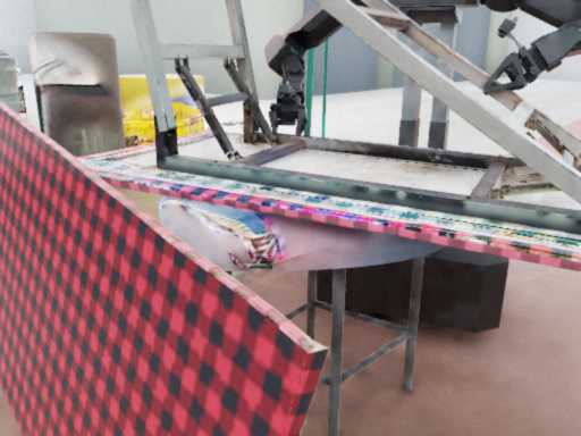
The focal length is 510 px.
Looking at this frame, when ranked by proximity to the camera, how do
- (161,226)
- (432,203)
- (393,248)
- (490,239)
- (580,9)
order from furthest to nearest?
(580,9), (393,248), (432,203), (490,239), (161,226)

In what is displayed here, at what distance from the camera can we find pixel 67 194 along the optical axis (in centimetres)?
86.4

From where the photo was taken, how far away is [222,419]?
0.540 meters

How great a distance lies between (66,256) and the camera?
0.861m

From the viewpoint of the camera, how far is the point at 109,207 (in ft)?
2.444

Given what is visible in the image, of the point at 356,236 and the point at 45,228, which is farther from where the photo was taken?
the point at 45,228

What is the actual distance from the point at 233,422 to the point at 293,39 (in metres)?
1.436

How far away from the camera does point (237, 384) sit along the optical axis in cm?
52.4

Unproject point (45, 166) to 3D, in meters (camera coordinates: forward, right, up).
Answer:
(0.943, -0.455, 0.096)

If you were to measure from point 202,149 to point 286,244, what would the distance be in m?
0.533

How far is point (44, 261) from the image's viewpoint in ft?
3.073

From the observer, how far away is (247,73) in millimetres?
1322

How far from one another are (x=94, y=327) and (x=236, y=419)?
351 millimetres

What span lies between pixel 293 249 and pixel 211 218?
14.7 cm

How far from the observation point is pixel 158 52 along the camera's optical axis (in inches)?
40.65

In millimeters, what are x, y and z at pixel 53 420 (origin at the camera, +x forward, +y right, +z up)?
(887, -414, -354)

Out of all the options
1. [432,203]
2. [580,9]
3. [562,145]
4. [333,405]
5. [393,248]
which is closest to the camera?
[432,203]

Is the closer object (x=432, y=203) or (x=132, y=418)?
(x=132, y=418)

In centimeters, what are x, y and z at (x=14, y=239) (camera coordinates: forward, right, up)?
(107.4, -58.5, -4.4)

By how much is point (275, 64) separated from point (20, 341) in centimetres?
108.5

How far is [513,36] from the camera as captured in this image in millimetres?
1051

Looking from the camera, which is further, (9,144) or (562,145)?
(9,144)

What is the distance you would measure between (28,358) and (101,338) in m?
0.340
